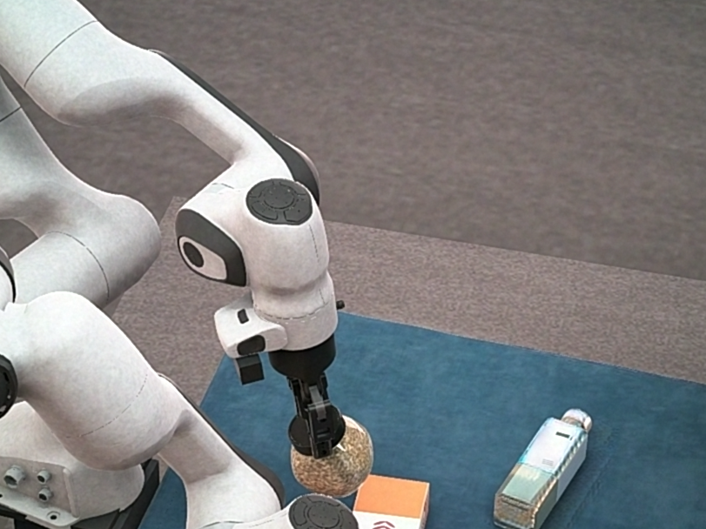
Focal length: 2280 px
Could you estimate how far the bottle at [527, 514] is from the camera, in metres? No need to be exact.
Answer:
2.8 m
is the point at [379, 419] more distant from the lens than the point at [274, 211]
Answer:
yep
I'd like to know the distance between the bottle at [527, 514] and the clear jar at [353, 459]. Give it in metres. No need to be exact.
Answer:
0.3 m
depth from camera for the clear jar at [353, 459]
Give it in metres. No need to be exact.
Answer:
2.6 m
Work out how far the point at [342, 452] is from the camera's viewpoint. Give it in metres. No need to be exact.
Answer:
2.6 m
